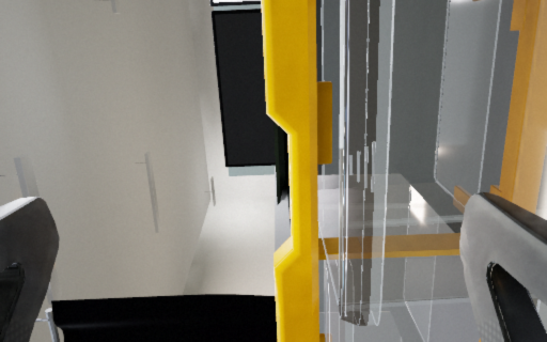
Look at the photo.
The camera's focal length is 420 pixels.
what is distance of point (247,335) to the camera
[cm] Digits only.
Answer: 149.2
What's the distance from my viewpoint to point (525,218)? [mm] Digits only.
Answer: 76
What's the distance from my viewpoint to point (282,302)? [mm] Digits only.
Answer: 184
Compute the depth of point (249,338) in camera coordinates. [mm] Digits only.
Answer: 1493
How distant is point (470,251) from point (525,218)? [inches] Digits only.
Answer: 0.7
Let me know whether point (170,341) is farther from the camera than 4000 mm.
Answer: no
